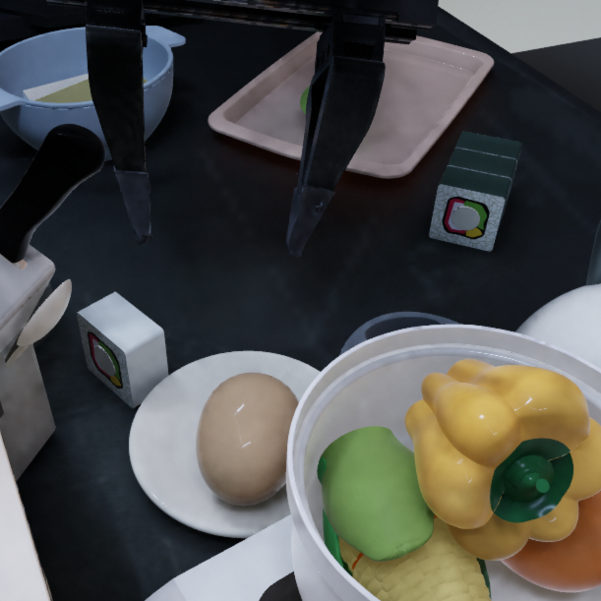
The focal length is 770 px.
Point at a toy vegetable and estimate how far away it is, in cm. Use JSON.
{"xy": [477, 439], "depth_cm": 19.3}
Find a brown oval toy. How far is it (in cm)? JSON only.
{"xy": [258, 400], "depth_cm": 29.7}
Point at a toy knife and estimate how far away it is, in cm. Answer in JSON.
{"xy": [66, 149], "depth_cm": 22.8}
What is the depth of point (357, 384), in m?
0.256
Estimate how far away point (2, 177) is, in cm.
49.9
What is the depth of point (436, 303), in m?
0.410
